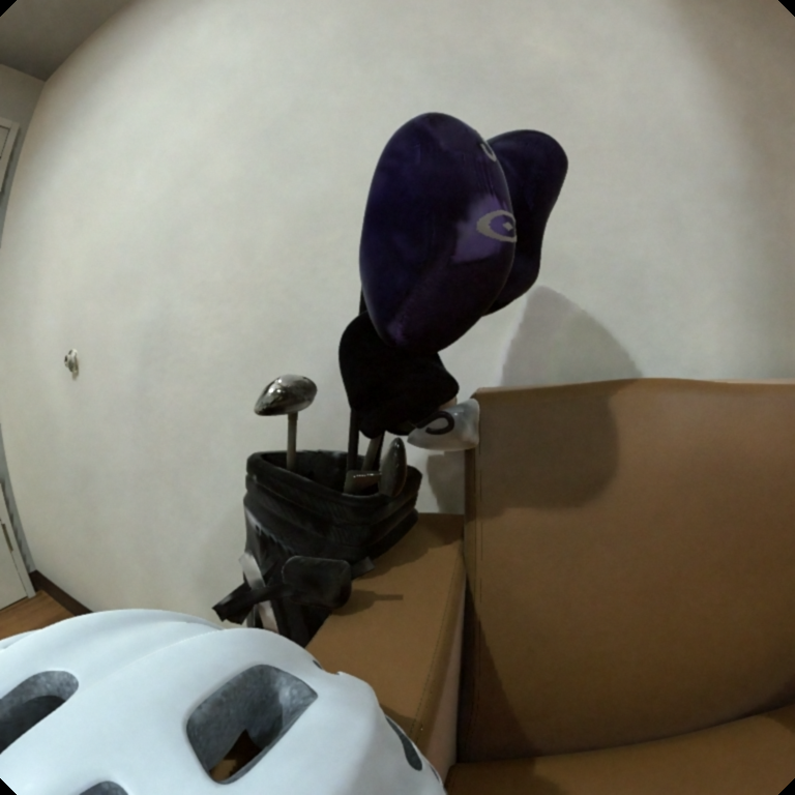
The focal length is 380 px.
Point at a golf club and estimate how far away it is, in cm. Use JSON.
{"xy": [392, 374], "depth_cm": 26.6}
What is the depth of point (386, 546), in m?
0.333
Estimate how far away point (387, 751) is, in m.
0.074
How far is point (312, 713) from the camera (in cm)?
7.5
